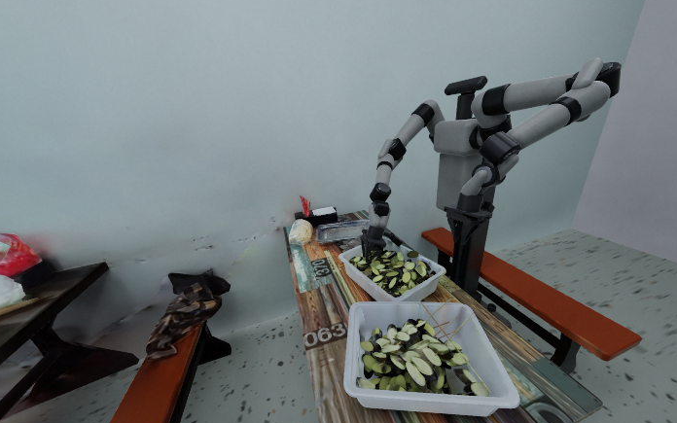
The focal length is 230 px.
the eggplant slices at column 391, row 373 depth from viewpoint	0.491m
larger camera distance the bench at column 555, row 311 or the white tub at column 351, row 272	The bench
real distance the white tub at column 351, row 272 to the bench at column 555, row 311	0.938m
